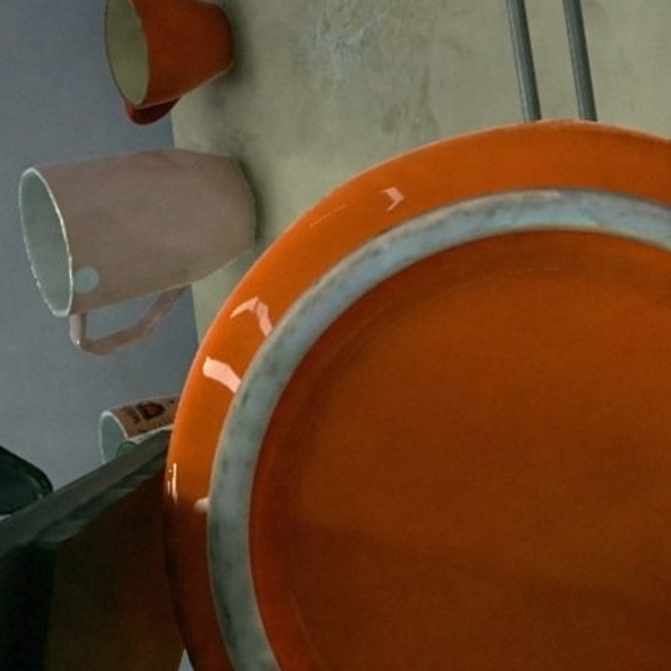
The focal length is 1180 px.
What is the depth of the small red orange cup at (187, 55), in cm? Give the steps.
Actual size ≈ 7.4 cm
Edges: (107, 55), (235, 55)
Apparent size = 235 − 107 = 128 px
Distance from the camera = focal length × actual size ÷ apparent size = 1180 × 7.4 ÷ 128 = 68.2 cm
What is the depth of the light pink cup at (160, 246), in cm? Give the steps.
Actual size ≈ 12.7 cm
Edges: (31, 265), (254, 234)
Apparent size = √((254 − 31)² + (265 − 234)²) = 225 px
Distance from the camera = focal length × actual size ÷ apparent size = 1180 × 12.7 ÷ 225 = 66.6 cm
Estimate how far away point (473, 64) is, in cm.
48.5
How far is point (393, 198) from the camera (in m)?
0.118
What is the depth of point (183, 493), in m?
0.121
